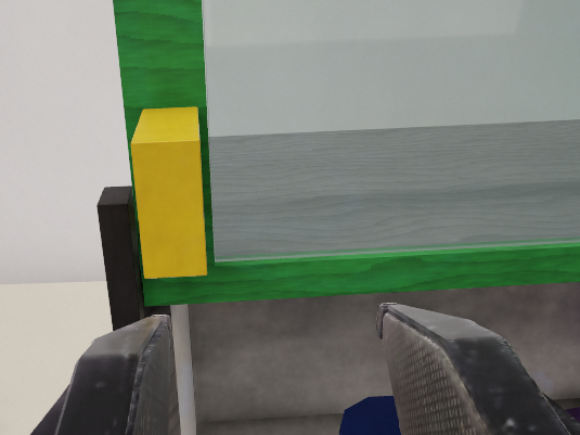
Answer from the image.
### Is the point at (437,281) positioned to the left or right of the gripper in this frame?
right

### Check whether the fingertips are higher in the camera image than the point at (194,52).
no

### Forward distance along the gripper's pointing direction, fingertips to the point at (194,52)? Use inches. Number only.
2.1

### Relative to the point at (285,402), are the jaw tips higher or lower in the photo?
higher

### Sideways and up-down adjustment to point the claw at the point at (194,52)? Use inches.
left 0.5 and up 1.3

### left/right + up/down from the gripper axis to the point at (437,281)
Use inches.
right 1.8 and down 0.8

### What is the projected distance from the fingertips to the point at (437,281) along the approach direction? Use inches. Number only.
2.0

